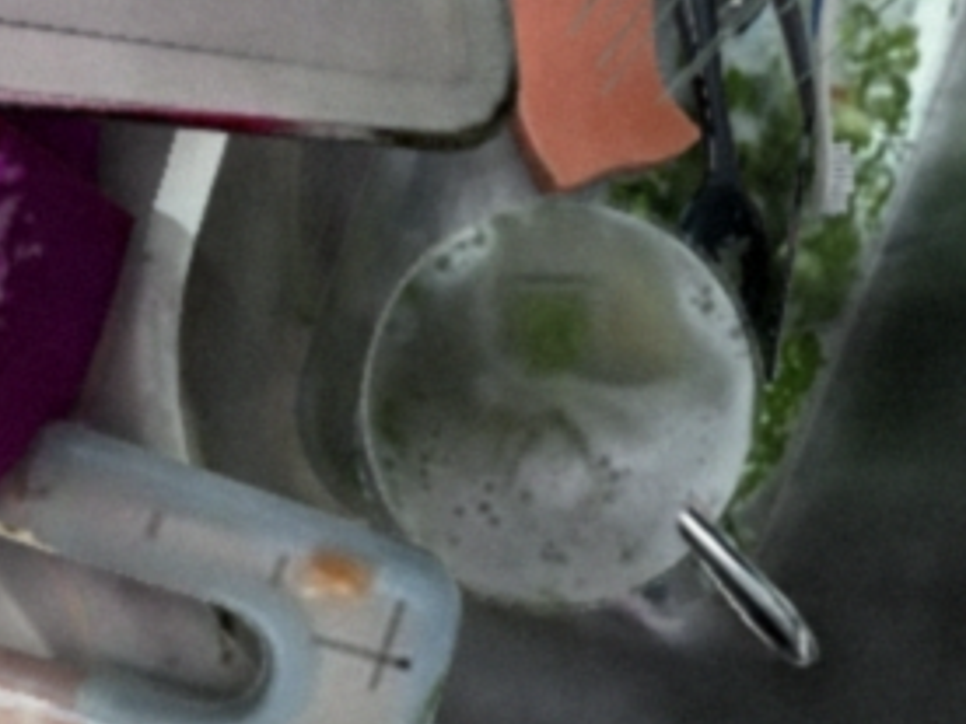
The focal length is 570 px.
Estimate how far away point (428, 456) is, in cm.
24.0
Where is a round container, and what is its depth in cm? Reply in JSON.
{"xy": [617, 355], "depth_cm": 24.3}
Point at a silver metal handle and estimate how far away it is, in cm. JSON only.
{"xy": [708, 540], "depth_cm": 24.7}
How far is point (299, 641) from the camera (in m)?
0.113
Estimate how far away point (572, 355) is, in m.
0.241
